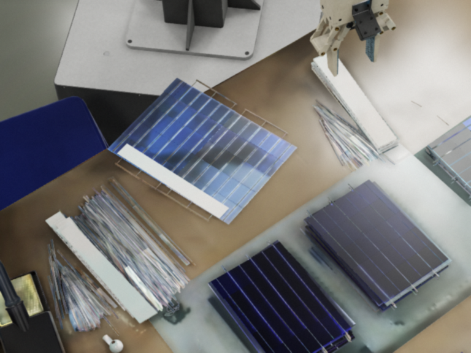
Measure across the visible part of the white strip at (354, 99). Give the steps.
Physical span ≈ 3.0 cm
Edges: (347, 105), (363, 93)
Span in pixels = √((363 - 347)² + (105 - 93)²) = 20 px
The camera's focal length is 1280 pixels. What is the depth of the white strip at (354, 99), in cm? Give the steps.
Distance = focal length · physical span / span in pixels = 1280 · 3.0 / 20 = 192.0 cm
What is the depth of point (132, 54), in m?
2.520
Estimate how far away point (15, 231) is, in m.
1.749
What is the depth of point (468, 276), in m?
1.680
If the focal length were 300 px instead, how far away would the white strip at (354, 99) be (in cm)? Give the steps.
Distance = focal length · physical span / span in pixels = 300 · 3.0 / 20 = 45.0 cm
